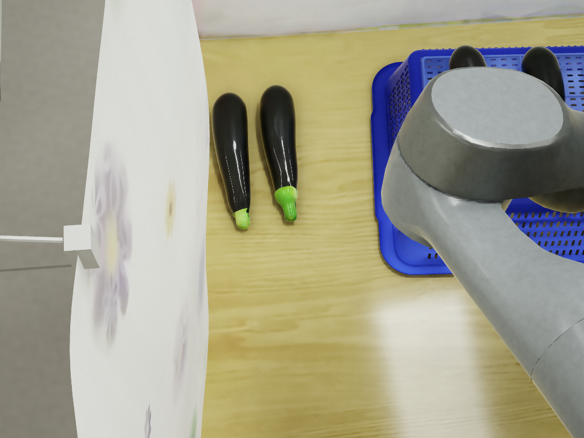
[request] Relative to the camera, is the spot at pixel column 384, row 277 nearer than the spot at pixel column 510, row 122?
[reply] no
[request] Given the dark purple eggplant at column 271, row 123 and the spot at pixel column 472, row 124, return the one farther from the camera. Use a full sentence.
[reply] Between the spot at pixel column 472, row 124 and the dark purple eggplant at column 271, row 123, the one that lies farther from the camera is the dark purple eggplant at column 271, row 123.
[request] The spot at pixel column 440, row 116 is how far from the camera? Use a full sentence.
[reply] The depth of the spot at pixel column 440, row 116 is 0.77m.
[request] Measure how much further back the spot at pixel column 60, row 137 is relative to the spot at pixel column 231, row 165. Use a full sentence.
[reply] The spot at pixel column 60, row 137 sits deeper in the scene than the spot at pixel column 231, row 165, by 0.86m.
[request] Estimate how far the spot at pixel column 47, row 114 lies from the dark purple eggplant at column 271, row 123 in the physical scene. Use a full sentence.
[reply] The distance from the dark purple eggplant at column 271, row 123 to the spot at pixel column 47, row 114 is 0.98m.
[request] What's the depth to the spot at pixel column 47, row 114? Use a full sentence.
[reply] The spot at pixel column 47, row 114 appears at a camera distance of 2.22m.
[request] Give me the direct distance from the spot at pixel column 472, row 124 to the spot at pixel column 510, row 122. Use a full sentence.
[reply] The real-world distance between the spot at pixel column 472, row 124 and the spot at pixel column 510, row 122 is approximately 0.03m.
